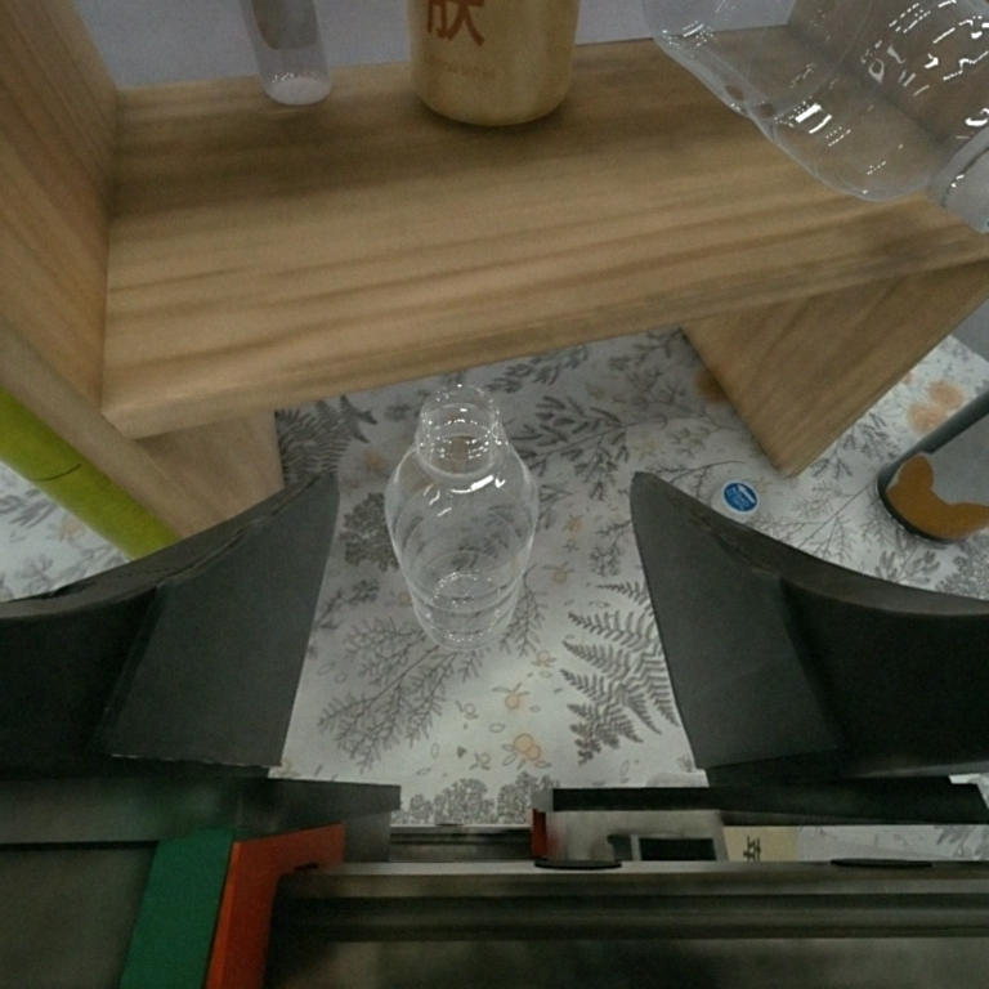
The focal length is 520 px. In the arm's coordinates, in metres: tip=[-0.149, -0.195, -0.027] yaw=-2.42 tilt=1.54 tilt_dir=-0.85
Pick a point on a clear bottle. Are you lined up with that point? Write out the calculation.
Clear bottle: at (294, 39)
Going straight down, the gripper lands at: (479, 538)
Gap right in the picture ≈ -0.081 m
Gap up in the picture ≈ 0.197 m
Picture right, in the arm's axes = (cos(yaw), sin(yaw)) = (cos(-2.42), sin(-2.42)) = (-0.751, -0.661)
Picture up, in the arm's axes = (-sin(yaw), cos(yaw)) = (0.661, -0.751)
Move = gap right × picture right + gap up × picture up = -0.081 × (-0.751, -0.661) + 0.197 × (0.661, -0.751) = (0.191, -0.094) m
Goal = tip + move = (-0.149, -0.195) + (0.191, -0.094) = (0.042, -0.289) m
Distance to move = √(0.191² + (-0.094)²) = 0.213 m
Lined up (within 0.02 m)? 0.213 ≥ 0.02, so no
